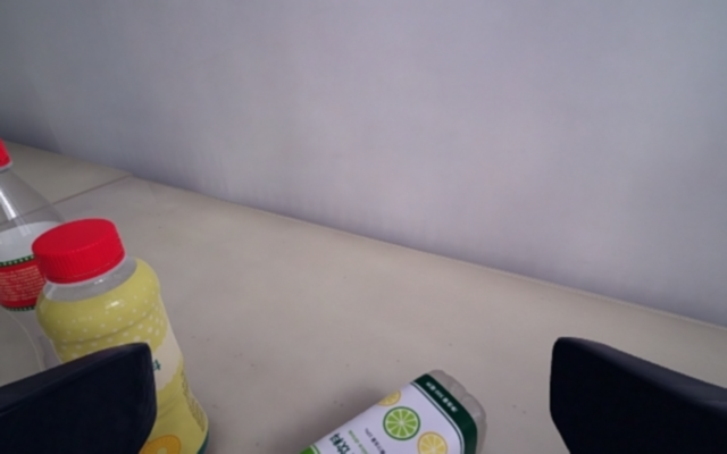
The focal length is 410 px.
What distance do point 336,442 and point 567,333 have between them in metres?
0.277

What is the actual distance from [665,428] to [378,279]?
0.445 metres

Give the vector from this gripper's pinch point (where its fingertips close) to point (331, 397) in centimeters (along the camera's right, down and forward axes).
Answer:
(-2.6, 11.3, 25.6)

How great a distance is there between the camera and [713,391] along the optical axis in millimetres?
65

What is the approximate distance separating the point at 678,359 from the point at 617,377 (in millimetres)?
410

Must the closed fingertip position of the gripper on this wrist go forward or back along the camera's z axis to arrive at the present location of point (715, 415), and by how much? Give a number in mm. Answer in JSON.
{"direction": "back", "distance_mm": 47}

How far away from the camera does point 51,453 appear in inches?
2.75

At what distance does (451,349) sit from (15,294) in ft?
1.193

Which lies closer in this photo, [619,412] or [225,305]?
[619,412]

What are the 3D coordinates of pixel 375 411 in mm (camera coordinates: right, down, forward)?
(8, 127, 281)

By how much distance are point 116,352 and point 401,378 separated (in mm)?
320

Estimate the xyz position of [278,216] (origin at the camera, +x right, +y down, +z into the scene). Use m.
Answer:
(-0.138, -0.018, 0.664)

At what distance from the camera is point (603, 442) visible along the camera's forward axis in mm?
81

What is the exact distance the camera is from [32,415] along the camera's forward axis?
0.217ft

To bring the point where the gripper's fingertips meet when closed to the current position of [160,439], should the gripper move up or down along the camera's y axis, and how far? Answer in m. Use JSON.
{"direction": "down", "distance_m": 0.107}

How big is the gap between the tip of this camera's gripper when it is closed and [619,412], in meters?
0.057

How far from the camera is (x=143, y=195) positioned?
29.55 inches

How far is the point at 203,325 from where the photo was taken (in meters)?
0.445

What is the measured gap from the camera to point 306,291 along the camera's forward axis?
19.37 inches

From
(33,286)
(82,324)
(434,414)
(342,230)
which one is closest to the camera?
(82,324)

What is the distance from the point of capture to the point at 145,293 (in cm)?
23.7

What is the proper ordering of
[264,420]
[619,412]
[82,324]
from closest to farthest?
[619,412] < [82,324] < [264,420]

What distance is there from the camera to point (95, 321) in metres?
0.218

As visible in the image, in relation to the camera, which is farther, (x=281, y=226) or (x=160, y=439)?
(x=281, y=226)

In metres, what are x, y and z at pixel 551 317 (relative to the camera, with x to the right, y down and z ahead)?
(0.203, 0.098, 0.441)

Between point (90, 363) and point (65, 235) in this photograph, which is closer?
point (90, 363)
